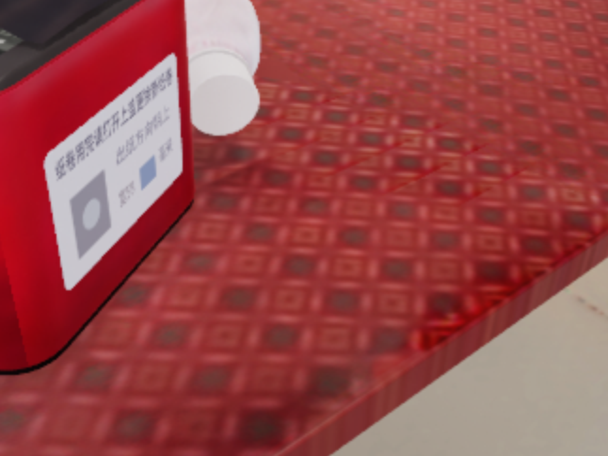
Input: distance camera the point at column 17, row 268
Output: 25.6 cm
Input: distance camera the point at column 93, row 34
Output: 25.4 cm
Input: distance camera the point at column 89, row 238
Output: 28.2 cm
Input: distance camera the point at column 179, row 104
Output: 31.6 cm
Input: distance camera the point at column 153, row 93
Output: 29.4 cm
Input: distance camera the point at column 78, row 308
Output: 28.8 cm
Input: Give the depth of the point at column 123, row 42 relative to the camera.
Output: 26.9 cm
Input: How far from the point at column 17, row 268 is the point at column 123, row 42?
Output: 7.4 cm
